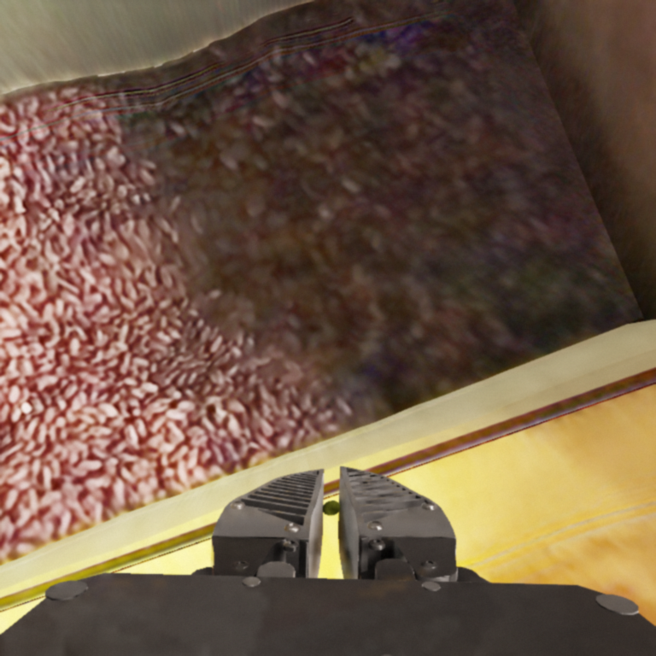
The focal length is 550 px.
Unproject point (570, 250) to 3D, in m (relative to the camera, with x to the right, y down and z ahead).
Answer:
(0.172, -0.055, 0.393)

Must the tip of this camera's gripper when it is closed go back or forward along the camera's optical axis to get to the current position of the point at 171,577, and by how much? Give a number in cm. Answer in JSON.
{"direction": "back", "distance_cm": 11.0}

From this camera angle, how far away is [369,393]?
365 millimetres

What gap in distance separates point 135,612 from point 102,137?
0.389m

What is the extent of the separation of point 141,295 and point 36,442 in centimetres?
12.1

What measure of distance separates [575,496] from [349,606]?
0.254m

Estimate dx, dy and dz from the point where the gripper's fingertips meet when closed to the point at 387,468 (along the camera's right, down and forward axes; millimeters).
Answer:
(23, -4, 37)

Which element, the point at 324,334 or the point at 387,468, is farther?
the point at 324,334

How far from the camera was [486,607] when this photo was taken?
0.229ft

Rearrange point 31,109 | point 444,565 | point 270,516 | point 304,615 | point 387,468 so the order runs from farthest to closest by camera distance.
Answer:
point 31,109 → point 387,468 → point 270,516 → point 444,565 → point 304,615

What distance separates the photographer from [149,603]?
6.9cm

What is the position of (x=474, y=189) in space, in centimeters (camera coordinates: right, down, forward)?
(10.4, -9.8, 39.3)

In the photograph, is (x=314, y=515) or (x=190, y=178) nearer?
(x=314, y=515)

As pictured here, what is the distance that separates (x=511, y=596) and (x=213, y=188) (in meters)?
0.364

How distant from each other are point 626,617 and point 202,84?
0.406m

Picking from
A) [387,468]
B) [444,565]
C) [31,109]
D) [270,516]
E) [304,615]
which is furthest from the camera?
[31,109]

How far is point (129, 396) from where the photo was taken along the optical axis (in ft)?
1.258

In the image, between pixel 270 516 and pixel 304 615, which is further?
pixel 270 516

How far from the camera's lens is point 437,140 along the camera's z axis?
39.4 cm

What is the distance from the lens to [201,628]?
6.4 cm

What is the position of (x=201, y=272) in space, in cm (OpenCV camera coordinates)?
(-9.2, -4.0, 40.3)

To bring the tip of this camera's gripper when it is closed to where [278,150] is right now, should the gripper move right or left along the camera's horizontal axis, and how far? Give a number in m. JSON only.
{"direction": "left", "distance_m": 0.036}

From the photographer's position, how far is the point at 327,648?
6.0cm

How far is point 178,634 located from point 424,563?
2.42 inches

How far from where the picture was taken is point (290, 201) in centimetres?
39.2

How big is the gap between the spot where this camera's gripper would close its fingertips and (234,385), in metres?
0.203

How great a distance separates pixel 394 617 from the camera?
0.220 ft
